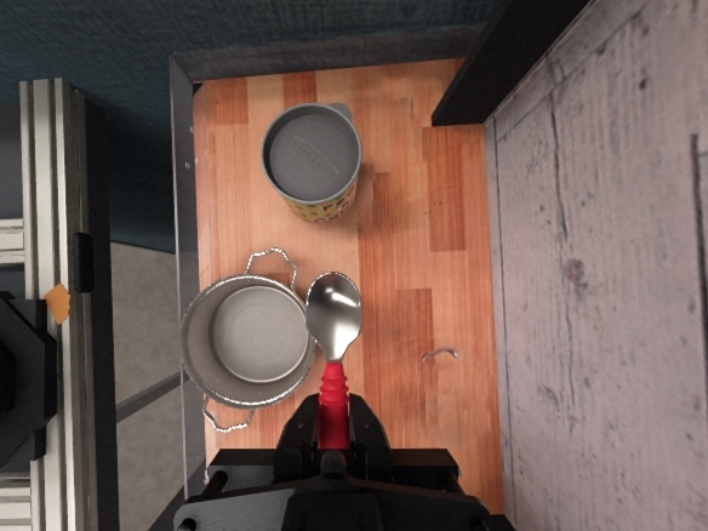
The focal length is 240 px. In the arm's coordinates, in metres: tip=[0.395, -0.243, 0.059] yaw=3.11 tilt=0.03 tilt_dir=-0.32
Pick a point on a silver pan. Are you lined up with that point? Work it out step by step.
Silver pan: pixel (258, 355)
Spot straight below the gripper: (336, 369)
Error right in the image ~ -0.071 m
Error up in the image ~ 0.013 m
Image right, in the arm's axes = (cos(yaw), sin(yaw)) = (cos(3.11), sin(3.11)) = (-1.000, 0.032)
Image up, in the arm's axes = (-sin(yaw), cos(yaw)) = (-0.032, -1.000)
Move = error right * image right + error up * image up = -0.071 * (-1.000, 0.032) + 0.013 * (-0.032, -1.000) = (0.071, -0.015) m
New position = tip + move = (0.395, -0.243) + (0.071, -0.015) = (0.466, -0.258) m
Distance to move = sqrt(0.071**2 + (-0.015)**2) = 0.073 m
Lined up (within 0.02 m)? 0.073 >= 0.02, so no
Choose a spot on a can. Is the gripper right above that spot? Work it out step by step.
Can: pixel (306, 165)
Spot straight below the gripper: (336, 369)
Error right in the image ~ -0.020 m
Error up in the image ~ 0.160 m
Image right, in the arm's axes = (cos(yaw), sin(yaw)) = (cos(3.11), sin(3.11)) = (-1.000, 0.032)
Image up, in the arm's axes = (-sin(yaw), cos(yaw)) = (-0.032, -1.000)
Move = error right * image right + error up * image up = -0.020 * (-1.000, 0.032) + 0.160 * (-0.032, -1.000) = (0.015, -0.161) m
New position = tip + move = (0.395, -0.243) + (0.015, -0.161) = (0.410, -0.404) m
Distance to move = sqrt(0.015**2 + (-0.161)**2) = 0.162 m
Lined up (within 0.02 m)? 0.162 >= 0.02, so no
